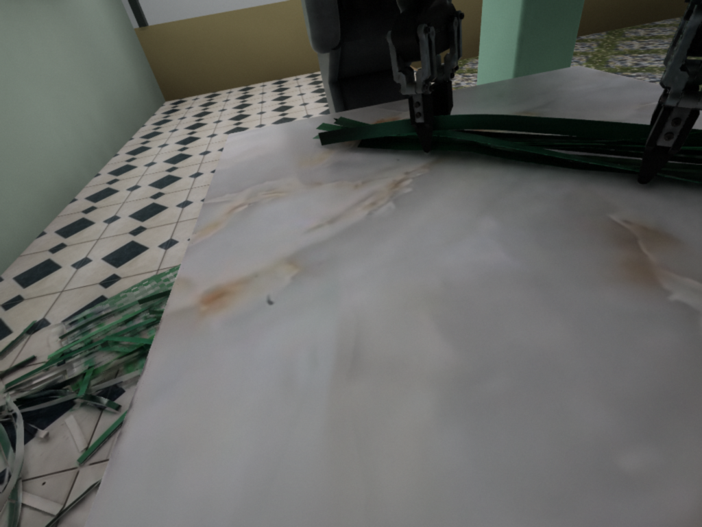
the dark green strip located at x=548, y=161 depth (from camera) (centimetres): 33.5
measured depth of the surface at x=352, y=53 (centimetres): 75.1
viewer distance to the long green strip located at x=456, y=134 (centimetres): 36.9
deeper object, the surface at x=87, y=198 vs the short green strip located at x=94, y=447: surface at x=87, y=198
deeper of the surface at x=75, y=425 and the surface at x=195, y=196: surface at x=195, y=196
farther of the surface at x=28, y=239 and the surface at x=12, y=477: surface at x=28, y=239
